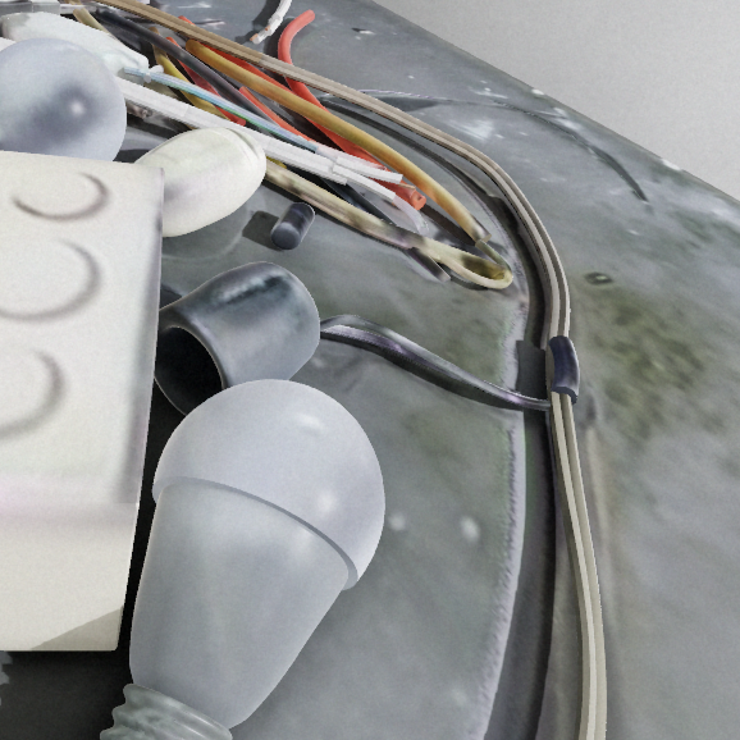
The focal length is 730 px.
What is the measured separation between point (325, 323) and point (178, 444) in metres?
0.08

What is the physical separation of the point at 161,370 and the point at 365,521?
0.08 metres

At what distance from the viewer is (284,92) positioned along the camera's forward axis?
32.8 cm

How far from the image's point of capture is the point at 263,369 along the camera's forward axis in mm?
188

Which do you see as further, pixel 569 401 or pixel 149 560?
pixel 569 401

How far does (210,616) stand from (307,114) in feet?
0.83

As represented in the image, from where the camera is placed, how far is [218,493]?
0.456ft

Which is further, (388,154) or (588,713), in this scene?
(388,154)

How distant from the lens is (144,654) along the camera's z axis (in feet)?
0.43

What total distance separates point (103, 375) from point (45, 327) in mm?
16

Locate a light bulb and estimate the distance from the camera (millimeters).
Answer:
(218, 607), 132 millimeters

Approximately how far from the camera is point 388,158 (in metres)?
0.31

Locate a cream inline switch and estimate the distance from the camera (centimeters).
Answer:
(195, 156), 23.9 centimeters

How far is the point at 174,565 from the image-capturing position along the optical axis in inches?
5.35

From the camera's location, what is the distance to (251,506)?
13.8cm

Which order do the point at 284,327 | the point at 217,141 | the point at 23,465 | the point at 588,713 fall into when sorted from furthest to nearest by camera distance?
the point at 217,141
the point at 284,327
the point at 588,713
the point at 23,465

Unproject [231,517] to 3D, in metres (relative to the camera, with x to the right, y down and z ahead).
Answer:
(-0.026, 0.027, 0.137)

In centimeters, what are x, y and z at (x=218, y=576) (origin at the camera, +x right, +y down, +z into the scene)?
(-2.8, 3.7, 13.3)

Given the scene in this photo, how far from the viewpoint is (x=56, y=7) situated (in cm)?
33.1
